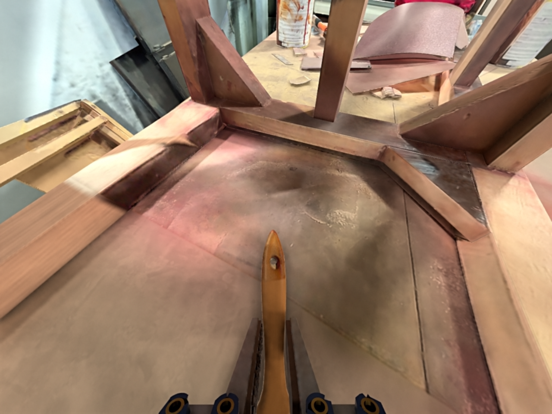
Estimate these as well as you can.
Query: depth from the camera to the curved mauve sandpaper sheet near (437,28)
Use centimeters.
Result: Roughly 45.2 centimeters.
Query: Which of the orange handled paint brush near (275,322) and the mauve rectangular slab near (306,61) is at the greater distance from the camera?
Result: The mauve rectangular slab.
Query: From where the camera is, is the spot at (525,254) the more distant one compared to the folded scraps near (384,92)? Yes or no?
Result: No.
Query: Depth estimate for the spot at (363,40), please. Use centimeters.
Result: Roughly 50.4 centimeters.
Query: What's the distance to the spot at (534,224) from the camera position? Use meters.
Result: Roughly 0.161 meters.
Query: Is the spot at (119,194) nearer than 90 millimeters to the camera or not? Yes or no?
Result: No.
